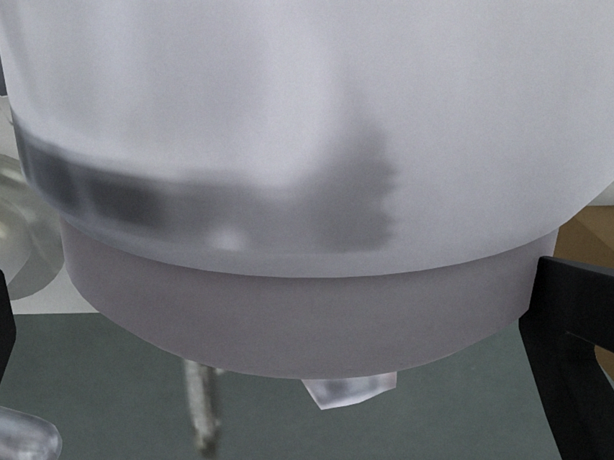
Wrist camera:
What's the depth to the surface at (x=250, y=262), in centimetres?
I'd estimate 8.0 cm.
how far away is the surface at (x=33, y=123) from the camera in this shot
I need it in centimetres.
That's 8.8 cm.
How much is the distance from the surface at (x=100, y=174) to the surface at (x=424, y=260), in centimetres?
My estimate is 4.4 cm.
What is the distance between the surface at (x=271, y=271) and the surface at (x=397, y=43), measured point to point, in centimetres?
~3.3 cm
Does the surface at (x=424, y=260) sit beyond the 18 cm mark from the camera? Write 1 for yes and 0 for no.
0
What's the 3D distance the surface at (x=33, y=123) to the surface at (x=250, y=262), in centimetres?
Around 3.8 cm, point to point.
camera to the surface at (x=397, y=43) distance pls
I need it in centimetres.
It's roughly 6.7 cm from the lens.
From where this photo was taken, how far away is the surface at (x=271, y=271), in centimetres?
That's 8.2 cm.
